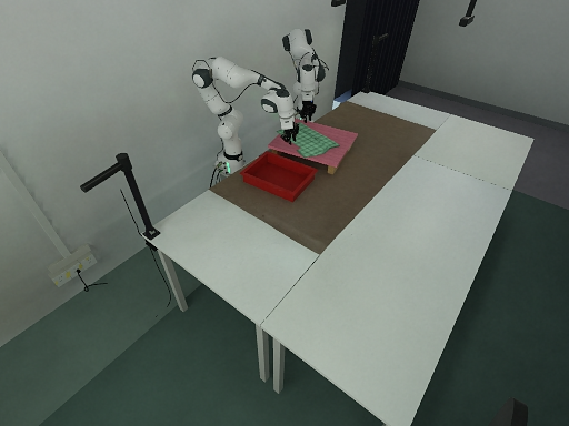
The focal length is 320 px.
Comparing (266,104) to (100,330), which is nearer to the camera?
(266,104)

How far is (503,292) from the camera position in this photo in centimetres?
233.1

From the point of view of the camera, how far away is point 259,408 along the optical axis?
1.758 m

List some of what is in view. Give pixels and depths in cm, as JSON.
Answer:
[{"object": "tub", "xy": [262, 171], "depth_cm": 206.9}, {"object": "pink platform", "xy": [278, 143], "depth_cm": 214.6}]

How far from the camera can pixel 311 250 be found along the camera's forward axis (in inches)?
63.17

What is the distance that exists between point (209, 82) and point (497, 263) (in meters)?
2.464

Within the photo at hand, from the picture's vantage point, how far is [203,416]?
67.95 inches

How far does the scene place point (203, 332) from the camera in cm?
206.7

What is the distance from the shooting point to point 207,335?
2.051m

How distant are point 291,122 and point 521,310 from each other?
79.86 inches

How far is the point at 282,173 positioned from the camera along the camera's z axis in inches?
80.94

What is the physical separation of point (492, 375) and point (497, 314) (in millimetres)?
452

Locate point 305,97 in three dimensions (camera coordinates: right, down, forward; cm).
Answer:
(12.7, -71.8, 200.2)

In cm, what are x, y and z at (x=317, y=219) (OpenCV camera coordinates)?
(17.9, 3.3, 176.8)

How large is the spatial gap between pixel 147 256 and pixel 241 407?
132.2cm

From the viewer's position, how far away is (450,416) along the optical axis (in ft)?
5.741

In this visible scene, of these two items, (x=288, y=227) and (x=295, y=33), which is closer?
(x=288, y=227)

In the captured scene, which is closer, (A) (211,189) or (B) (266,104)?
(B) (266,104)
